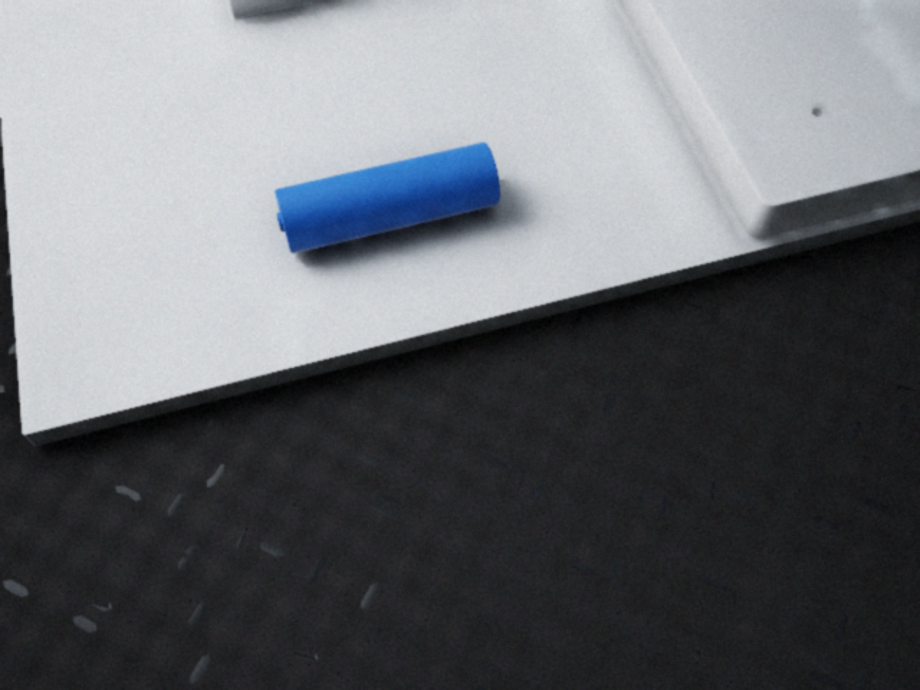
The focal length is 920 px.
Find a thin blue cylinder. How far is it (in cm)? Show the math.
Location: (410, 203)
Endpoints: (279, 222), (497, 172)
Size in pixels = √((497 - 279)² + (222 - 172)²) = 224 px
True size ≈ 5.0 cm
Depth = focal length · true size / size in pixels = 920 · 5.0 / 224 = 20.5 cm
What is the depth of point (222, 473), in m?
0.20
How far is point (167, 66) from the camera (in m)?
0.24
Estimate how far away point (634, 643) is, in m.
0.18
